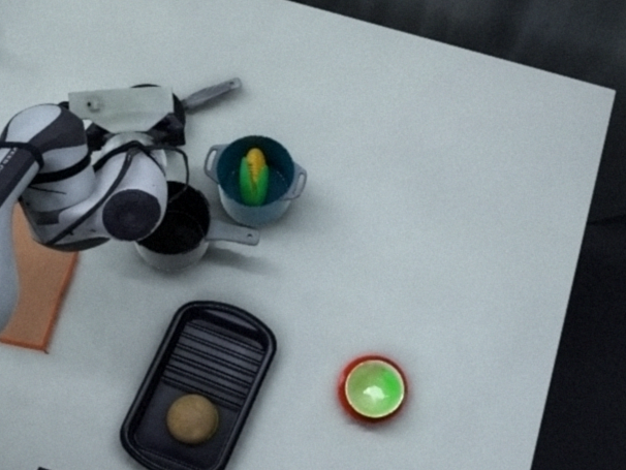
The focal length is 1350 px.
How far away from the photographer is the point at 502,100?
82.76 inches

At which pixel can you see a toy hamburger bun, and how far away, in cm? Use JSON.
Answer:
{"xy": [185, 414], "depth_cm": 187.5}

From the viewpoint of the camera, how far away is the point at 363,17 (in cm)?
231.9

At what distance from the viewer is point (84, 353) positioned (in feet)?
6.346

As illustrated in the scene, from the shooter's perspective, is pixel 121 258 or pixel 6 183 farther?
pixel 121 258

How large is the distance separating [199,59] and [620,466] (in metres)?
1.236

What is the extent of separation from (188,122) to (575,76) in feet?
2.313

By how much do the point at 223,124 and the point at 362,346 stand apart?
40.8 centimetres

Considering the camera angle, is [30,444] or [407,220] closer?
[30,444]

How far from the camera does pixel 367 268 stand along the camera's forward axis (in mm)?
1993

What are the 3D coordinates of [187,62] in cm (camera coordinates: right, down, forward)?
(-19.4, -26.7, 210.8)

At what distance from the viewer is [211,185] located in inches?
80.09

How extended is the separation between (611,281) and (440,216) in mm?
935

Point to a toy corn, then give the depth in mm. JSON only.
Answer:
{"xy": [252, 183], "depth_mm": 1983}

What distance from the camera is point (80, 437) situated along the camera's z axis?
6.203 ft

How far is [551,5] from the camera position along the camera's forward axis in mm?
2143

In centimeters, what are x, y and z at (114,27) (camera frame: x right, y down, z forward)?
(-30.8, -32.3, 212.6)

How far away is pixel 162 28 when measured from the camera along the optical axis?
212.9 cm

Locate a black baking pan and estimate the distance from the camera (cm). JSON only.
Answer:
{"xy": [229, 338], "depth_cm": 194.4}

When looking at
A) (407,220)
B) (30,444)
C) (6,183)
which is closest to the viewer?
(6,183)

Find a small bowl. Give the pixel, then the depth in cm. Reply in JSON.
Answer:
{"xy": [377, 395], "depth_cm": 191.7}
